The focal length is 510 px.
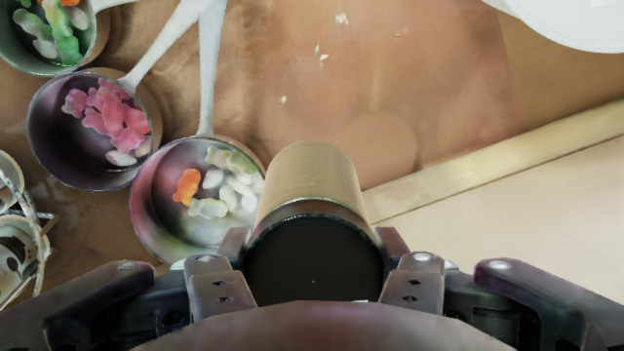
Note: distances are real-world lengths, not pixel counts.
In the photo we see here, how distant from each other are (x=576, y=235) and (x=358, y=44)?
0.543 feet

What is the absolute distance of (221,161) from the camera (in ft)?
1.08

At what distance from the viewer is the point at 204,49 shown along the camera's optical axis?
11.21 inches

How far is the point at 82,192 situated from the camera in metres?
0.35

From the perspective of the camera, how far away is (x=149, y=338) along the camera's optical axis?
0.420 ft

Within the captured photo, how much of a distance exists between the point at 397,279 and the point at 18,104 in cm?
30.7

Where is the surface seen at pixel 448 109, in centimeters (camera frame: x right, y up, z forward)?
(8.9, 4.3, 33.5)

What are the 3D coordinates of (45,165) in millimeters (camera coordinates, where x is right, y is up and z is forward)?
(-160, 6, 308)

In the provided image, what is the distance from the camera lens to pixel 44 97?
305mm

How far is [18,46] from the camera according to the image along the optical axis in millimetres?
307

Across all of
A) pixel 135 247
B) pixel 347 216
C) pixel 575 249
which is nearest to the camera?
pixel 347 216

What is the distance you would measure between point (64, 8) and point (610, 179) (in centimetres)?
32.1

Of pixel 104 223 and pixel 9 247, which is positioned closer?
pixel 9 247

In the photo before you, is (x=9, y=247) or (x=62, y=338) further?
(x=9, y=247)

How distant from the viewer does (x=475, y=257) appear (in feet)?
0.82

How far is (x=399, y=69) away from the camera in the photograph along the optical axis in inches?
12.80

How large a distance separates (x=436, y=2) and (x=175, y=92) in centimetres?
17.1

